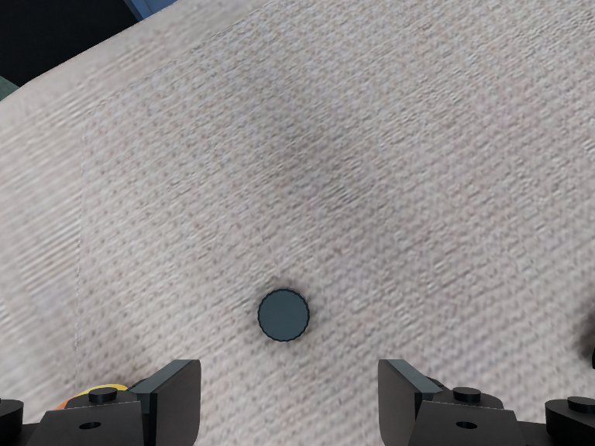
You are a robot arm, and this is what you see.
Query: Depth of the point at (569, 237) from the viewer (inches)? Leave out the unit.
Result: 10.1
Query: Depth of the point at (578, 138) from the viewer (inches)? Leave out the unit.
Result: 10.4
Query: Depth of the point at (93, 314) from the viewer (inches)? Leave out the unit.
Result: 10.2
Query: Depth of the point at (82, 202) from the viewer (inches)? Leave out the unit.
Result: 10.5
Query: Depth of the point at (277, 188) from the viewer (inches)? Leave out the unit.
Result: 10.4
